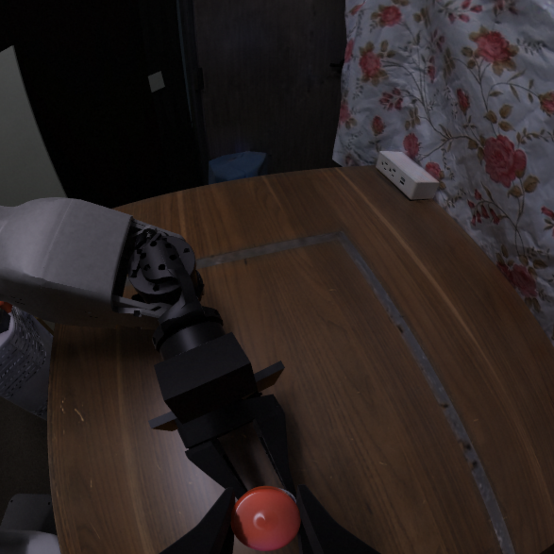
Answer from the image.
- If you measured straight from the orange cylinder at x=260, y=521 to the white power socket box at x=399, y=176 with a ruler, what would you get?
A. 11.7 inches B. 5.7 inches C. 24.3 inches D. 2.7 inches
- C
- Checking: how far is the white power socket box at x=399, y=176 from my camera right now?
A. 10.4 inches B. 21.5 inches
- B
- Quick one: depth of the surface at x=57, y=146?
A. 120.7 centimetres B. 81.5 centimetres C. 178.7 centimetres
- A
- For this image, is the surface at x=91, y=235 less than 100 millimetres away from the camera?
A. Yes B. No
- B
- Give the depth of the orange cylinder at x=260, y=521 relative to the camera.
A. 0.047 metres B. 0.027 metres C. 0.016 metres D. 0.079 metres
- D
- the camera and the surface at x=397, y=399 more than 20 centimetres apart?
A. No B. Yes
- B
